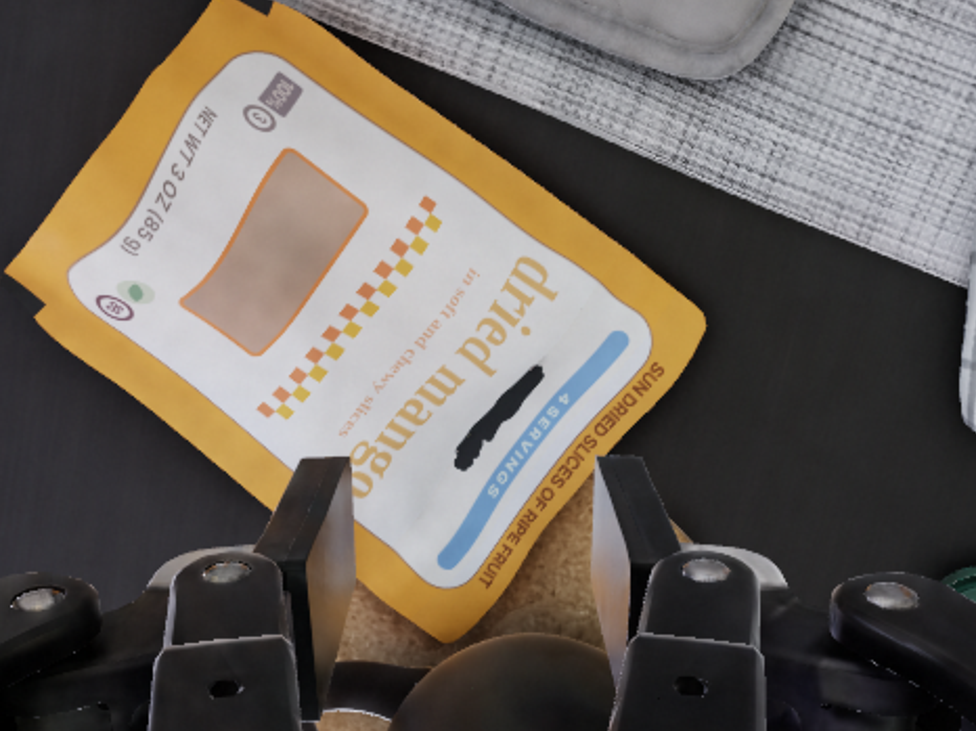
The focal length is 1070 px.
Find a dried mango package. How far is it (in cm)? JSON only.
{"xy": [250, 304], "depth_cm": 32.5}
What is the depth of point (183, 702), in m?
0.086
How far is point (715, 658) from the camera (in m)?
0.092
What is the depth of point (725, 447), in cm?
38.2
